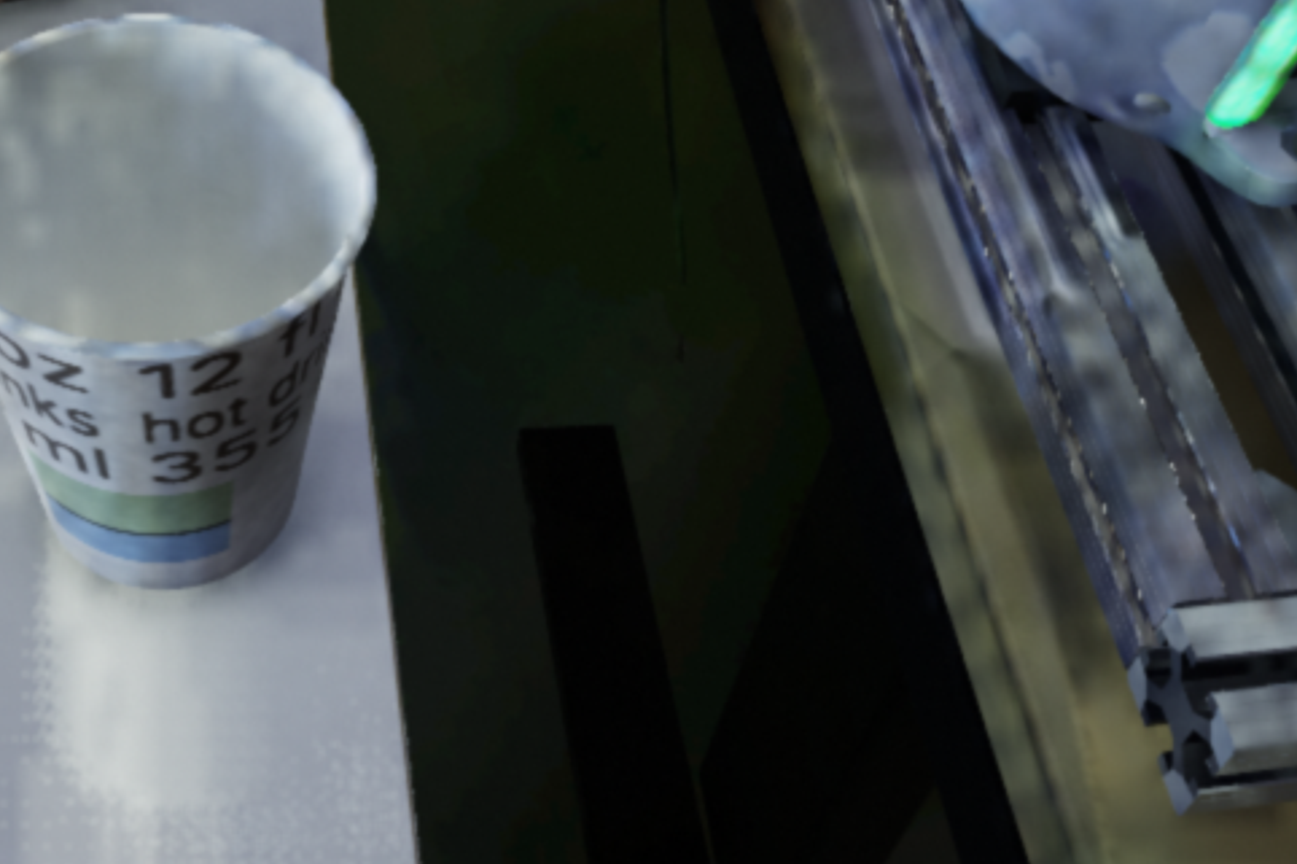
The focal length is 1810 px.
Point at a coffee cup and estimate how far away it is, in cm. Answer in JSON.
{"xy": [63, 181], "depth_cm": 39.7}
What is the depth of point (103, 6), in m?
0.537
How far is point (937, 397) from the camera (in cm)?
53.0
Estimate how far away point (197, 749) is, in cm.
39.9
